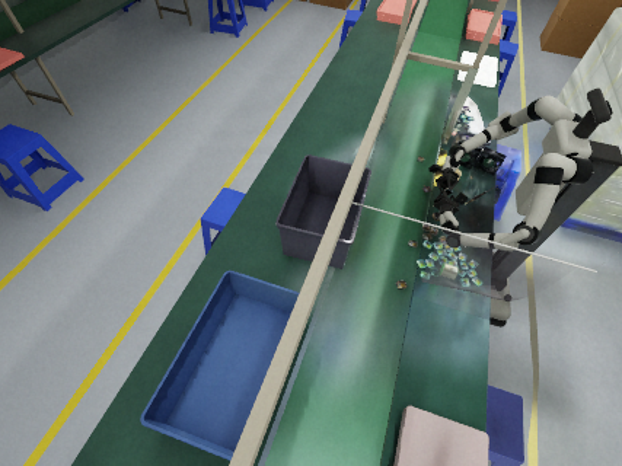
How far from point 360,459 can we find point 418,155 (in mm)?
1569

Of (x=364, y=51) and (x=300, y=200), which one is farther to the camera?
(x=364, y=51)

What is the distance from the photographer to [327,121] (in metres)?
2.154

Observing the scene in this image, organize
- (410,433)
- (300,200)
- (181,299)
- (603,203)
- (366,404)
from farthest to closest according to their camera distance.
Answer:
(603,203), (300,200), (181,299), (366,404), (410,433)

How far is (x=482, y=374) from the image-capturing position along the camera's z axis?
126.4 cm

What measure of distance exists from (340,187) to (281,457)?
1.146 meters

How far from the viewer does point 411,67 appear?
8.492 ft

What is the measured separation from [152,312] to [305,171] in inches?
52.35

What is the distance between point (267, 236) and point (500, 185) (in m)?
2.206

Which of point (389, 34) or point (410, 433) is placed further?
point (389, 34)

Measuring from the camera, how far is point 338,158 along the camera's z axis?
195.7cm

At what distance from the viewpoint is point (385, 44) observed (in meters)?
2.789

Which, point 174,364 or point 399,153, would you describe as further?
point 399,153

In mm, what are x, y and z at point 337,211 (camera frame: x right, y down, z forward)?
(84, -67, 1070)

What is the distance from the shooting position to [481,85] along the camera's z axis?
2.474 metres

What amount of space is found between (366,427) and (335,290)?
0.523 metres

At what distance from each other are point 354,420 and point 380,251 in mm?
720

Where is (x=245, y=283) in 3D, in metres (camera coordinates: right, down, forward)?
(-0.253, 0.195, 1.341)

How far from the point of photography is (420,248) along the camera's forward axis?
1603 mm

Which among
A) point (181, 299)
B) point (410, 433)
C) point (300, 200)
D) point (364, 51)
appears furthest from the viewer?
point (364, 51)

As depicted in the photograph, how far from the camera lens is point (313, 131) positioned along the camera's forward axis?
2090 mm

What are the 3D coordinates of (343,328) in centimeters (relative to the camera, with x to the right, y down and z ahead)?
(13.0, 38.2, 136.6)

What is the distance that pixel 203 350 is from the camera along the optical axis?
1.285 metres
